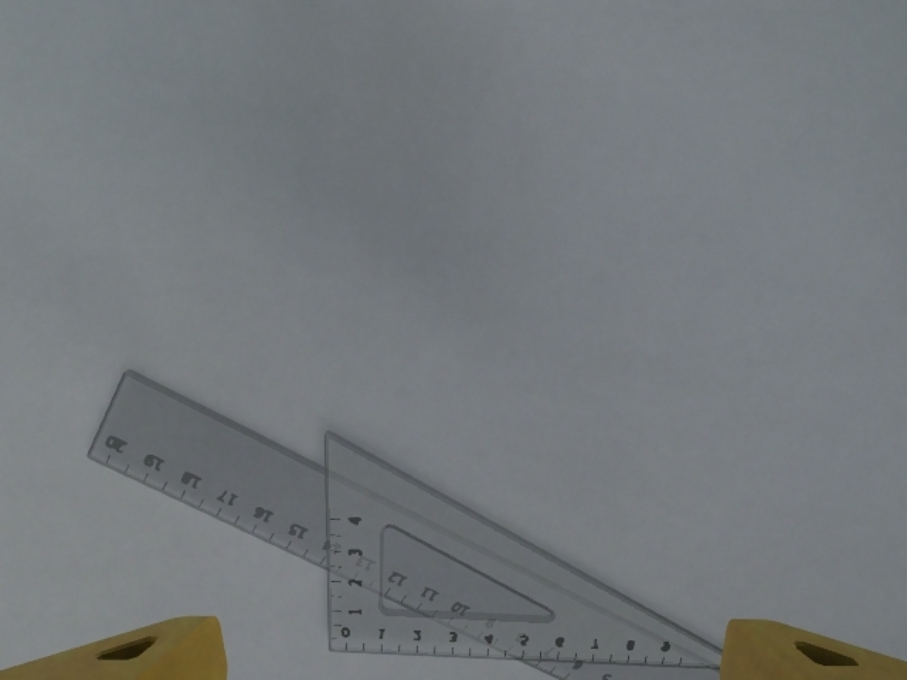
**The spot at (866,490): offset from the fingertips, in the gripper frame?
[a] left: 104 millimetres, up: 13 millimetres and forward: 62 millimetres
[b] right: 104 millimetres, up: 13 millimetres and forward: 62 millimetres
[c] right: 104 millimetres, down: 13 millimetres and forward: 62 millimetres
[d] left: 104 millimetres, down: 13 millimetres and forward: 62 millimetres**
[c] right: 104 millimetres, down: 13 millimetres and forward: 62 millimetres

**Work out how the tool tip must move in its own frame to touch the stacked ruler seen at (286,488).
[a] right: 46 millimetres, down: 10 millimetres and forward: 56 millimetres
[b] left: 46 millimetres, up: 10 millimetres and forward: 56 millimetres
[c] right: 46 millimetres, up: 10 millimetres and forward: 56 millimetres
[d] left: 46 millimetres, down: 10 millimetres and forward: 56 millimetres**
[d] left: 46 millimetres, down: 10 millimetres and forward: 56 millimetres

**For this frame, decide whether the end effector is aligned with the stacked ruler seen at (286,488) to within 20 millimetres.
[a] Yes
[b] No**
[b] No

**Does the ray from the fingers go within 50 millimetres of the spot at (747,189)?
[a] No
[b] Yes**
[a] No

